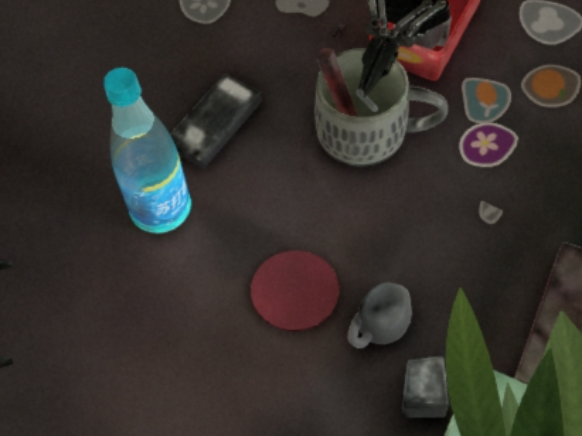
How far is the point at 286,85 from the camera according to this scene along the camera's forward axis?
1136 mm

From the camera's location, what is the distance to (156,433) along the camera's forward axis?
929 mm

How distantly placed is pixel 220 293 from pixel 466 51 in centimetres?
41.6

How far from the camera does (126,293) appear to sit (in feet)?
3.304

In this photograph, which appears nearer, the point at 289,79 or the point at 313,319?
the point at 313,319

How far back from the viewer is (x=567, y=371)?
0.497 meters

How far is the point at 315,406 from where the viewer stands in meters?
0.935

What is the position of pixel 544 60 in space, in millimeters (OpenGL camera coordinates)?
(291, 182, -1135)

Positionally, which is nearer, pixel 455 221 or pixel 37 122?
pixel 455 221

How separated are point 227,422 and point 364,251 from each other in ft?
0.756

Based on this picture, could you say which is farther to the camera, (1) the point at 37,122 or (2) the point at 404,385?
(1) the point at 37,122

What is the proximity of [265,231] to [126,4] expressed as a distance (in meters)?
0.381

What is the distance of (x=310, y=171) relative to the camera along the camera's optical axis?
42.24 inches

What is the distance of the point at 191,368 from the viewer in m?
0.961

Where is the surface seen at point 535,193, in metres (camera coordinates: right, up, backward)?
(0.259, 0.026, -1.045)

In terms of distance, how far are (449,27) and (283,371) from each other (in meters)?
0.464

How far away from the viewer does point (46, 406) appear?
94.8 cm
